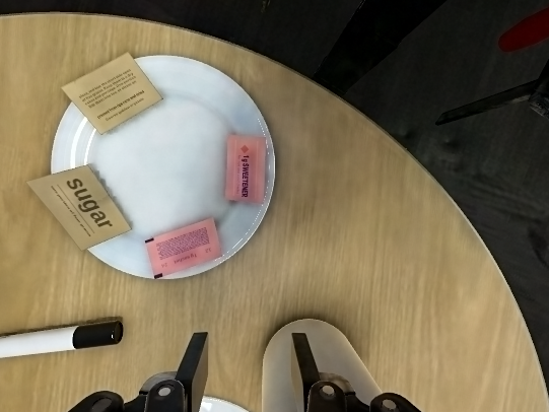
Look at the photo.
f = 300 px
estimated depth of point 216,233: 25.6 cm
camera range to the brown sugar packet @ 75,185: 24.2 cm
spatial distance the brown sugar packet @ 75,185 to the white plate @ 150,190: 6.1 cm
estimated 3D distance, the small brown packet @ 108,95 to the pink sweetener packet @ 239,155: 12.0 cm
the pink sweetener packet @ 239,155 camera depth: 24.9 cm
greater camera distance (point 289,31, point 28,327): point 289,31
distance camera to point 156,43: 24.3 cm
